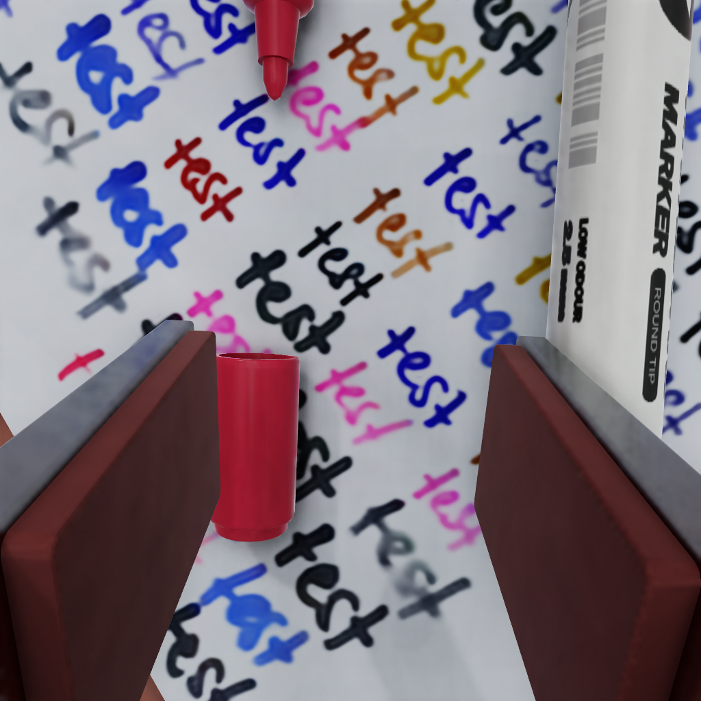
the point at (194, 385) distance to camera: 6.4 centimetres
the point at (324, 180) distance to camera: 11.9 centimetres
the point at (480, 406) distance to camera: 12.2 centimetres
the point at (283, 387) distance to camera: 10.7 centimetres
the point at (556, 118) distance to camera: 11.8 centimetres
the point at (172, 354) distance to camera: 6.4 centimetres
